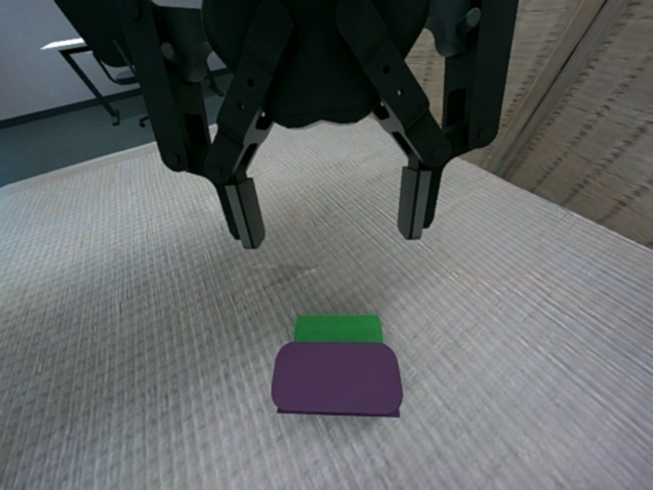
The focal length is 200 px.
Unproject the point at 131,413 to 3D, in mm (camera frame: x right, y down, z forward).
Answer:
(-150, 130, 157)

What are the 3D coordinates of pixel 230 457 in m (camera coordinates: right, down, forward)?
(-0.065, 0.144, 0.138)

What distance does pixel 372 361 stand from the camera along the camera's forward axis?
0.098 m

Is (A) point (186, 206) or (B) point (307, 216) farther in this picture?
(A) point (186, 206)

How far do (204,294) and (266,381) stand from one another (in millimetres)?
111

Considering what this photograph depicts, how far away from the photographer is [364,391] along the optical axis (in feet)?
0.301

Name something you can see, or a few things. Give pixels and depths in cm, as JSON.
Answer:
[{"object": "purple brick", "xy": [354, 373], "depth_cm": 9.6}]

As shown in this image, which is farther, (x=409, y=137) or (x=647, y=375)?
(x=647, y=375)

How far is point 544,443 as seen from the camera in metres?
0.130

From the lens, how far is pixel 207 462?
138 millimetres

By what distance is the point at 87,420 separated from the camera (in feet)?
0.515

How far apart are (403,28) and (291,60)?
0.042 m

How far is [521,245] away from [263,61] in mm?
286

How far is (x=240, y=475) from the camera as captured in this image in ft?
0.436

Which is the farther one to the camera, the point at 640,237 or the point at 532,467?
the point at 640,237

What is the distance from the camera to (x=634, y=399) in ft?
0.459

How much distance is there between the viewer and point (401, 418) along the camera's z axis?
0.144m

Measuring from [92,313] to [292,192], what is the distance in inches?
10.33
